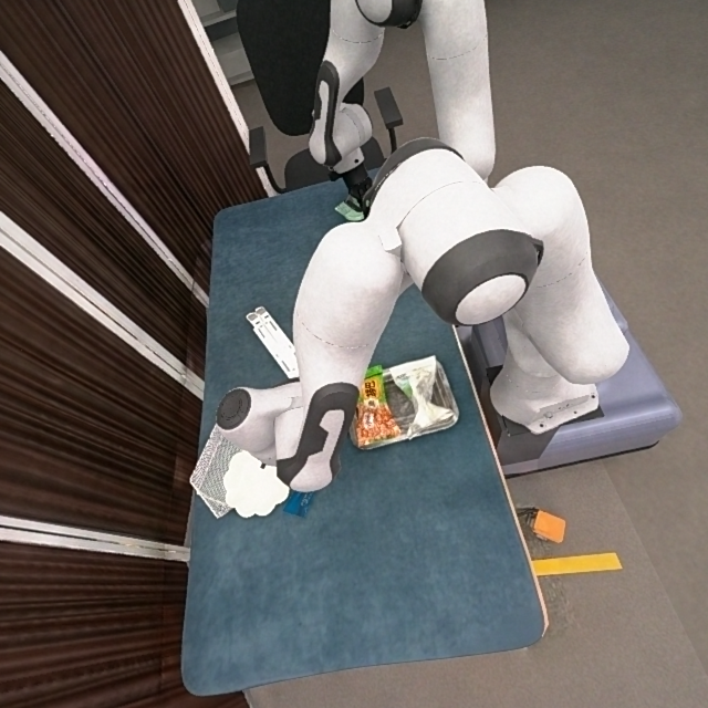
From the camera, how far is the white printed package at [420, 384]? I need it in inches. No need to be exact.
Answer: about 38 inches
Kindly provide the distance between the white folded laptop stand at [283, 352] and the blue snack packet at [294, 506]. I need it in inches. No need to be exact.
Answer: about 16 inches
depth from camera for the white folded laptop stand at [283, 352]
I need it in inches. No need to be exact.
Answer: about 44 inches
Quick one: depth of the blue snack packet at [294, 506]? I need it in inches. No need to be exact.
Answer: about 36 inches
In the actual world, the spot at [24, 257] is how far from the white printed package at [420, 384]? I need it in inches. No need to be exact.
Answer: about 42 inches
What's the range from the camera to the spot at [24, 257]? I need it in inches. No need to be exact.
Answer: about 41 inches
